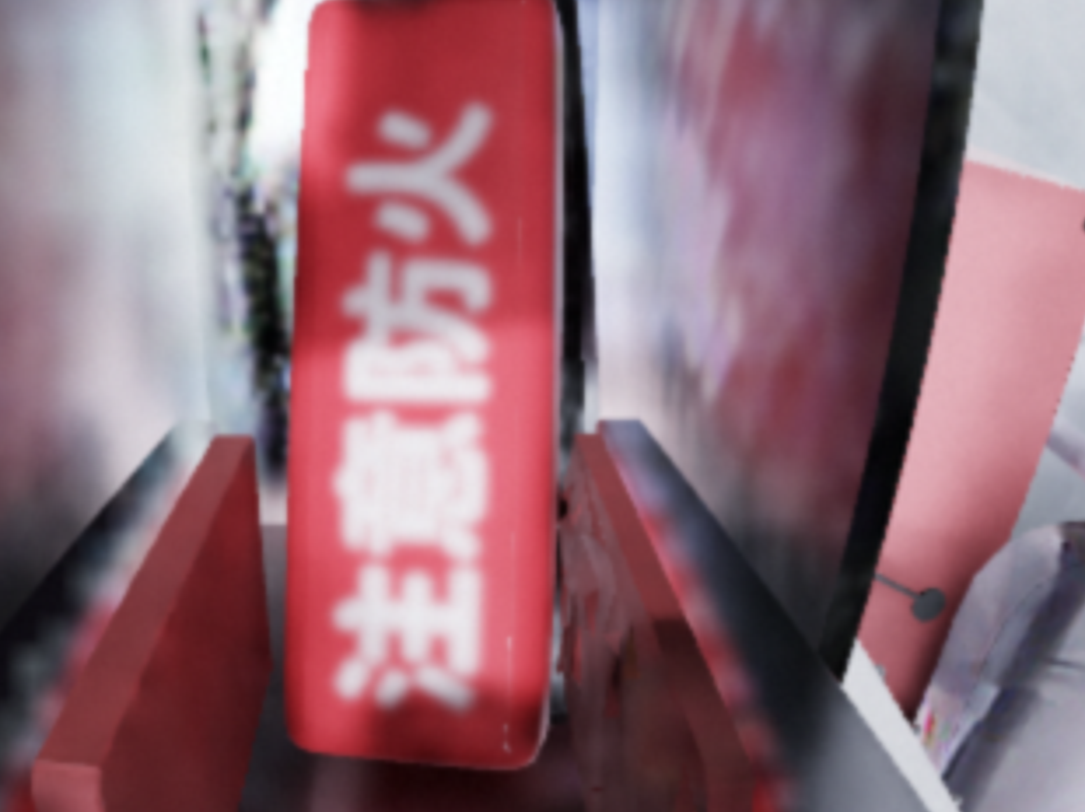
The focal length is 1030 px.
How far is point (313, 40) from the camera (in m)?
0.08
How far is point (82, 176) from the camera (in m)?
0.07
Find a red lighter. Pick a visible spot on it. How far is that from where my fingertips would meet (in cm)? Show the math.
Where the fingertips would meet: at (408, 556), depth ≈ 8.1 cm
Red lighter: at (400, 428), depth ≈ 7.8 cm
Ahead = object depth - fingertip depth = 7.8 - 8.1 = -0.3 cm
Right of the fingertips ≈ -0.1 cm
Down from the fingertips ≈ -1.0 cm
Distance = √(ahead² + right² + down²) = √((-0.3)² + (-0.1)² + (-1.0)²) = 1.0 cm
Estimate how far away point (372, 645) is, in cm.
7.8
